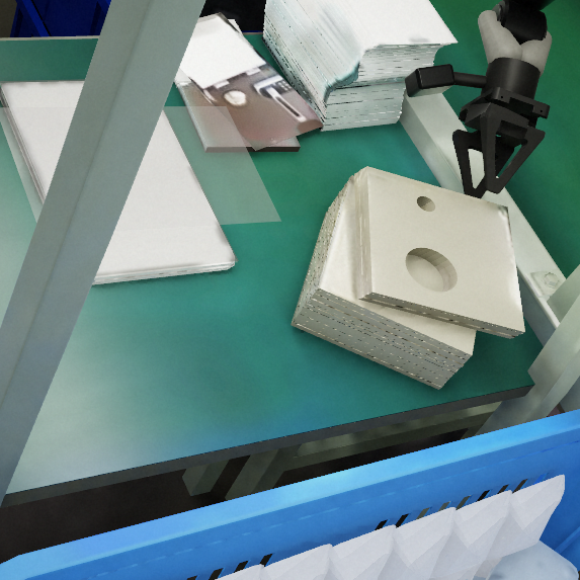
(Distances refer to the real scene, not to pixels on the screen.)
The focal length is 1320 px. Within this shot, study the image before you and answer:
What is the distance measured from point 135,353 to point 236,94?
1.282ft

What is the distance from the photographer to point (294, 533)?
1.049 m

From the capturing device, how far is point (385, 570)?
3.700 feet

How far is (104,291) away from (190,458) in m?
0.186

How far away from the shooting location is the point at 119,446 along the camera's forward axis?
1124 mm

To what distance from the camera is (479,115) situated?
1.368m

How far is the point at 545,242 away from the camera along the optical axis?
148.4cm

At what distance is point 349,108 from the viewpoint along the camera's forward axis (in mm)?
1484

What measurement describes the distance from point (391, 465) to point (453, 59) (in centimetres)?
73.8

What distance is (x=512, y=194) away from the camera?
4.980 ft

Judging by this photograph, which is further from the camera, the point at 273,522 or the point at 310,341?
the point at 310,341

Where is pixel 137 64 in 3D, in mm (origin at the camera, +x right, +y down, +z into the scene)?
(-82, -121, 711)

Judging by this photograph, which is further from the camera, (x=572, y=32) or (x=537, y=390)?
(x=572, y=32)

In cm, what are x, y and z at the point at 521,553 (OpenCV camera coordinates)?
(21.9, 24.8, 124.2)

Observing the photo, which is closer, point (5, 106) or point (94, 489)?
point (5, 106)

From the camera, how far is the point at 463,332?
1.266 meters

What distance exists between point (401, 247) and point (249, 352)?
7.18 inches
